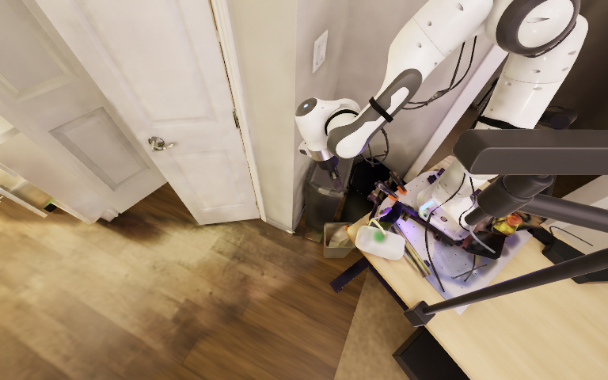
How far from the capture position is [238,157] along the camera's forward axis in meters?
1.316

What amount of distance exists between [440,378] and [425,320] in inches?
32.11

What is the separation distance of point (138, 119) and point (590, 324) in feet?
5.917

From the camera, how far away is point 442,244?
2.918 feet

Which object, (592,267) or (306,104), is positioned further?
(306,104)

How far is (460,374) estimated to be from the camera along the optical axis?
1229mm

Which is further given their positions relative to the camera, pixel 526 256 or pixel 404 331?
pixel 404 331

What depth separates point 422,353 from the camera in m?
1.271

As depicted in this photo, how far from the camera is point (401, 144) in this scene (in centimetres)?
147.3

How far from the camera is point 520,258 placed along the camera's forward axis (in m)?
0.881

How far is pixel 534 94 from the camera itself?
0.511 metres

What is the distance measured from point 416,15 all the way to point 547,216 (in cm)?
44.2

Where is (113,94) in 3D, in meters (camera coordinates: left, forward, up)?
(0.733, 0.924, 0.367)

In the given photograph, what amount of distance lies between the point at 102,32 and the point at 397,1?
1.067 m

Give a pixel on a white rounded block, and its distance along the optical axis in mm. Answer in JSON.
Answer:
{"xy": [376, 235], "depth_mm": 815}

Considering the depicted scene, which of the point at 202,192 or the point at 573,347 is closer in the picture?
the point at 573,347

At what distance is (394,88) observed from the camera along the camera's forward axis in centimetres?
50.4

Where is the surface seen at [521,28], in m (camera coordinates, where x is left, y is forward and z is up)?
(-0.360, 0.398, 0.267)

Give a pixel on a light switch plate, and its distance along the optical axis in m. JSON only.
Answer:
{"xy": [317, 43], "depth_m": 0.860}
